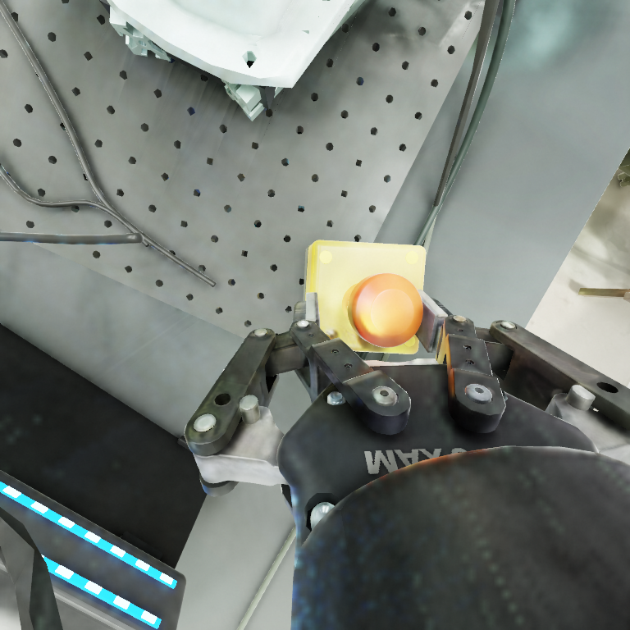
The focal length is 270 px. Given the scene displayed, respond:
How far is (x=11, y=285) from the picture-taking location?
0.718 ft

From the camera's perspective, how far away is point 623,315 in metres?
1.154

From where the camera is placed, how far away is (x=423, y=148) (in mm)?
218

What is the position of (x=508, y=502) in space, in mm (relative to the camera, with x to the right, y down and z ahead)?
(24, 23, 33)

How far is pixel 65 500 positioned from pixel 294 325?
17.1cm

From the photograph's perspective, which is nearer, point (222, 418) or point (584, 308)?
point (222, 418)

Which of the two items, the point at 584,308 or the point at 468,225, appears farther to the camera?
the point at 584,308

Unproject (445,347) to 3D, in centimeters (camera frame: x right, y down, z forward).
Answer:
(5.1, 1.3, 10.6)

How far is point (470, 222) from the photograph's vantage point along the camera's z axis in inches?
9.00

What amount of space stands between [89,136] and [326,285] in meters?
0.208

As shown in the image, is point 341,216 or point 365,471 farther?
point 341,216

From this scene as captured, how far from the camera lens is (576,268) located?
111.3cm

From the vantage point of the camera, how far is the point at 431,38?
0.199 meters

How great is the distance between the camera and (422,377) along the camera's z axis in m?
0.092

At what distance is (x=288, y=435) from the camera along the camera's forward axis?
7.3cm

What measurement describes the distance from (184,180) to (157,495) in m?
0.231

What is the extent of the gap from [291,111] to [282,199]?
0.064 metres
